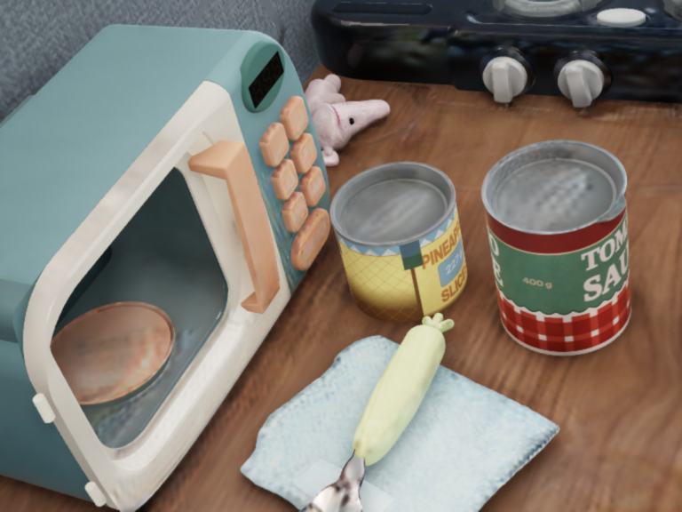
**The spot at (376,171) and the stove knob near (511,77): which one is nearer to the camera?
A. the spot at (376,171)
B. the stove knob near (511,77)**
A

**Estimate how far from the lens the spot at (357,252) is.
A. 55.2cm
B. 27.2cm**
A

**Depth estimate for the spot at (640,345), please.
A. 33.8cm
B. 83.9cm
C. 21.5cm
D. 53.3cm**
D

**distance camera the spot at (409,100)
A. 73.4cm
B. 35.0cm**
A

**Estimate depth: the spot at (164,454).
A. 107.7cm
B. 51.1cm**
B

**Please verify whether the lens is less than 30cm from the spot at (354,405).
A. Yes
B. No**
B

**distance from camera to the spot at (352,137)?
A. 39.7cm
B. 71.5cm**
B

